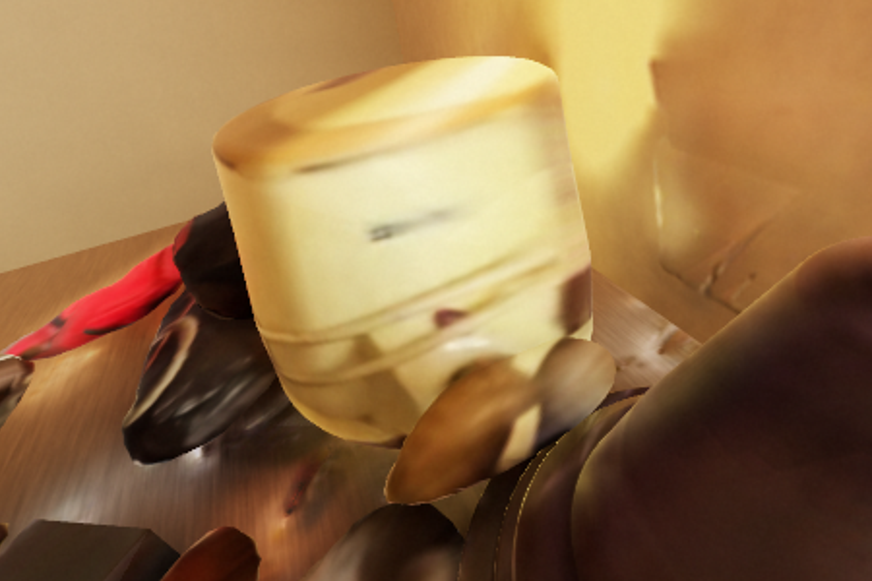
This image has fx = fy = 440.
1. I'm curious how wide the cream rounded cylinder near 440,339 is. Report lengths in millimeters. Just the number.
177
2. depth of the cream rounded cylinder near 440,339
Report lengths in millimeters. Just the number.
198
